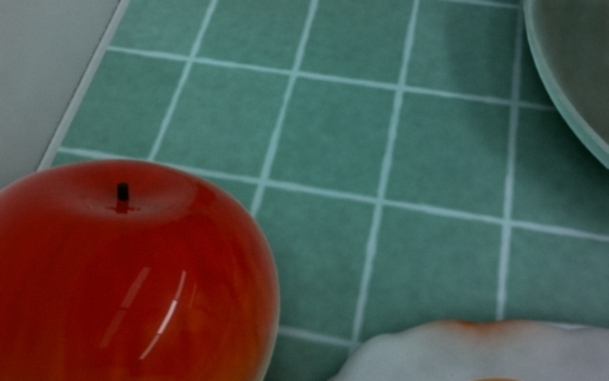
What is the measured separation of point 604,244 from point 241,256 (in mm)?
120

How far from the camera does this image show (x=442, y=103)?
0.751 feet

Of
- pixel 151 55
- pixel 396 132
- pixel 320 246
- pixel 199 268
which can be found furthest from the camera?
pixel 151 55

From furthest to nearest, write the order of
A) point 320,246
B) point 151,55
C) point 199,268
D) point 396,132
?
point 151,55
point 396,132
point 320,246
point 199,268

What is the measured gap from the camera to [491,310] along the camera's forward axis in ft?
0.62

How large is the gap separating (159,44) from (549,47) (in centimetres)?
14.2

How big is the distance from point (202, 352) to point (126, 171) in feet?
0.17

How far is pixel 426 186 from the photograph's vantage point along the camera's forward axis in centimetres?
21.2

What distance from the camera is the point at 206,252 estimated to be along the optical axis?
13.0 cm

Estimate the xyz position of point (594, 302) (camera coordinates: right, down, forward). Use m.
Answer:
(0.083, 0.032, 0.189)

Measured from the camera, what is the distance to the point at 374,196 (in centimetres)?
21.1

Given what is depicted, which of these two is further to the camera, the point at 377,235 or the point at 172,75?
the point at 172,75

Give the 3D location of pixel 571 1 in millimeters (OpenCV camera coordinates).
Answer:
(98, -69, 242)

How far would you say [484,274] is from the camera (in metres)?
0.20

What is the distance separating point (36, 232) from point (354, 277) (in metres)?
0.10

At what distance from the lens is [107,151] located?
22.6 centimetres

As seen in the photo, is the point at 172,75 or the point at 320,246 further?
the point at 172,75

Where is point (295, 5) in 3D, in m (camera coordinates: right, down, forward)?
(-0.004, -0.072, 0.257)

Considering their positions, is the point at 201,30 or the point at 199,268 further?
the point at 201,30

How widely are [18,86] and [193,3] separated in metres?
0.08

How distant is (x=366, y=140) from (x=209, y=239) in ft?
0.33

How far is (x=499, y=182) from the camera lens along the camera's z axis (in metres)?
0.21

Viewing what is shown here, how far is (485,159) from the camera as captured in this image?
0.22m
